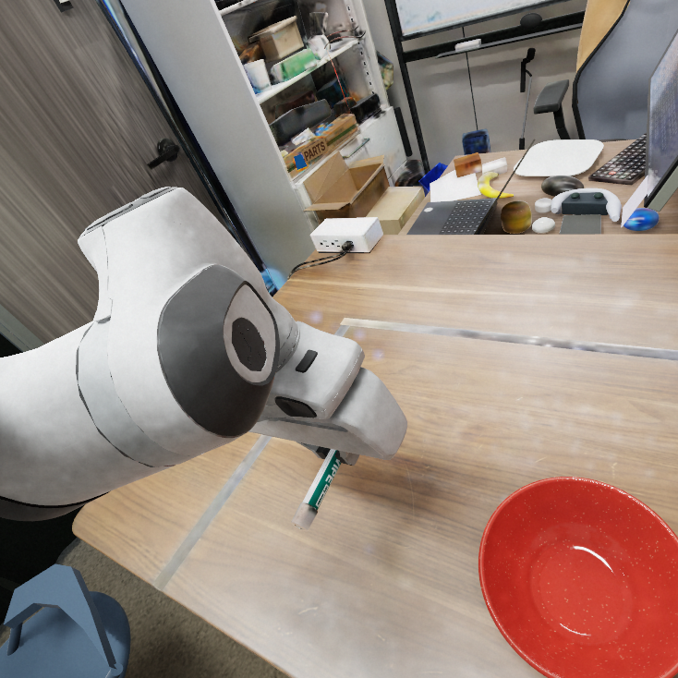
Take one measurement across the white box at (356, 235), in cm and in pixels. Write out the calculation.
True size ≈ 15.8 cm
Edges: (310, 235), (383, 235)
Size in the image = 383 − 310 = 73 px
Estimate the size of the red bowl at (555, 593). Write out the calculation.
True size ≈ 16.1 cm
Edges: (520, 656), (660, 517)
Size in the image = √((660 − 520)² + (656 − 517)²) = 197 px
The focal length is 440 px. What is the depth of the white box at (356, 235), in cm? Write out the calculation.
Depth = focal length × true size ÷ size in the image = 440 × 15.8 ÷ 73 = 95.2 cm
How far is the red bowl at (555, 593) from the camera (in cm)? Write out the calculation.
Depth = focal length × true size ÷ size in the image = 440 × 16.1 ÷ 197 = 36.0 cm
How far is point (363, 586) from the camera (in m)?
0.454
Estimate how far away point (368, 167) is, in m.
2.125
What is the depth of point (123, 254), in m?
0.248
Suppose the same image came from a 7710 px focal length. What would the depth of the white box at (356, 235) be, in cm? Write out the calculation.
Depth = focal length × true size ÷ size in the image = 7710 × 15.8 ÷ 73 = 1668.7 cm
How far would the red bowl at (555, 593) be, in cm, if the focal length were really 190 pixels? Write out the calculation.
Depth = focal length × true size ÷ size in the image = 190 × 16.1 ÷ 197 = 15.5 cm
